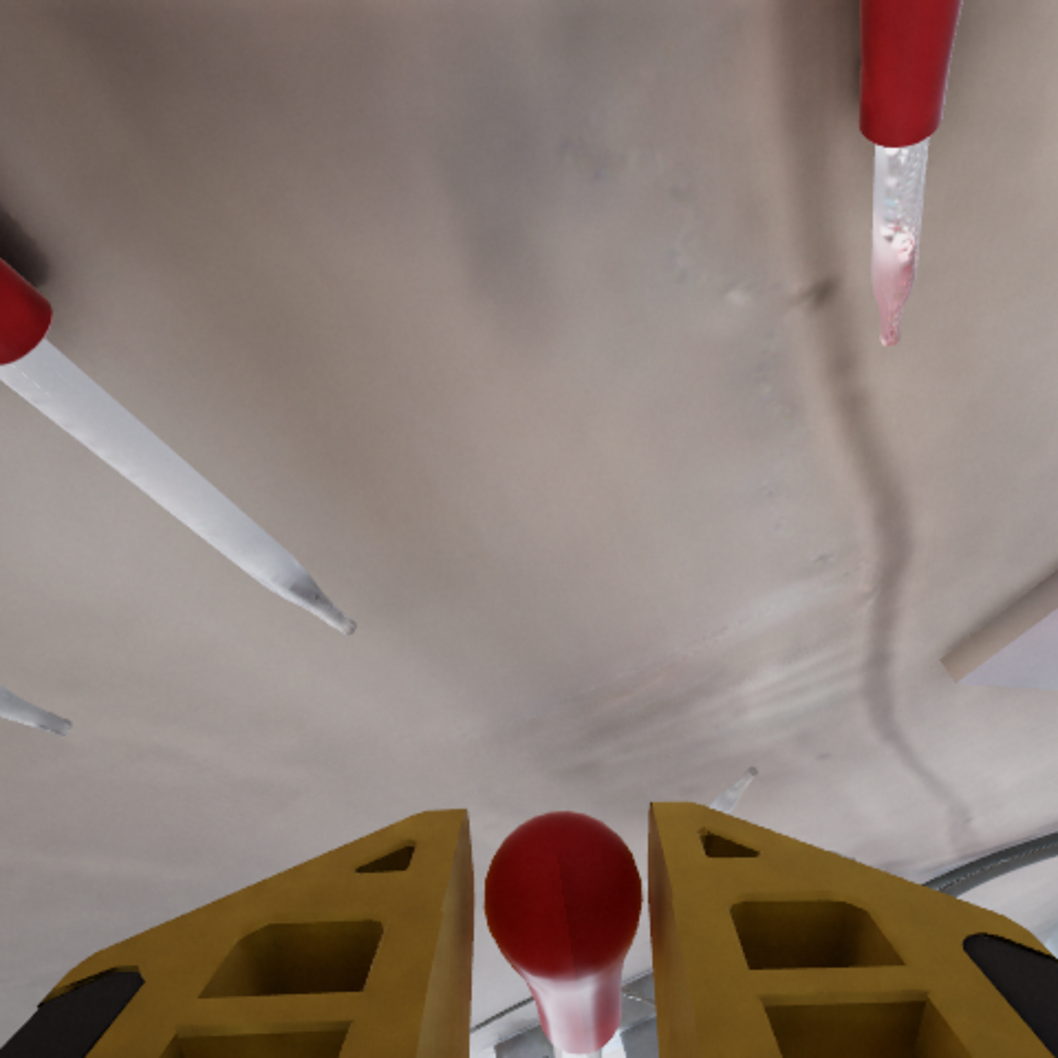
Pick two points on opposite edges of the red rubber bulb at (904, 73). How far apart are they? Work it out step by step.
Real size ≈ 1.0 cm
Opposite edges: (859, 73), (947, 73)
Size in the image = 947 - 859 = 88 px
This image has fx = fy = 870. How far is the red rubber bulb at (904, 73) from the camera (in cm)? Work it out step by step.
Distance = focal length * real size / size in the image = 870 * 1.0 / 88 = 9.9 cm
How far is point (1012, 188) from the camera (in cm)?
13.6
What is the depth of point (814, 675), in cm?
25.8
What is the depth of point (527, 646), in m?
0.196
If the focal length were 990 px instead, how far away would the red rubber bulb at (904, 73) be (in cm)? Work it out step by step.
Distance = focal length * real size / size in the image = 990 * 1.0 / 88 = 11.2 cm
